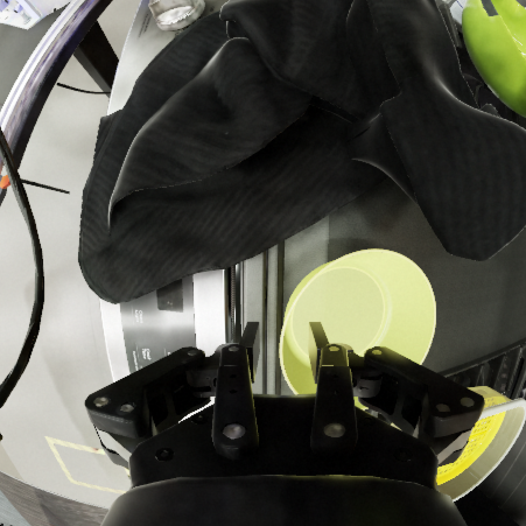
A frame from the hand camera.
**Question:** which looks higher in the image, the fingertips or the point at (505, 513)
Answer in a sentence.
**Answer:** The fingertips are higher in the image.

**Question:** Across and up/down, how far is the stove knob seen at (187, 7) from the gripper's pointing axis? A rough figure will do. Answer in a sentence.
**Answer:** It's 4in left and 11in up.

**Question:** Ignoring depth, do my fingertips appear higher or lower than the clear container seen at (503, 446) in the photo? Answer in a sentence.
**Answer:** The fingertips are higher in the photo.

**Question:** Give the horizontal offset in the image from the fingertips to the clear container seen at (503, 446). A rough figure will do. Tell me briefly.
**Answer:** About 13in right.

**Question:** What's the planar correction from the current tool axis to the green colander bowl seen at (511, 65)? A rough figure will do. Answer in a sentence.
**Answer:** Move 9in right and 9in up.

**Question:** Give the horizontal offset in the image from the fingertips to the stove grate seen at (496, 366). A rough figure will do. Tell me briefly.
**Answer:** About 12in right.

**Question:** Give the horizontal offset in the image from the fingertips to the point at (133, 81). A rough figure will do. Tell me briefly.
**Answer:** About 6in left.

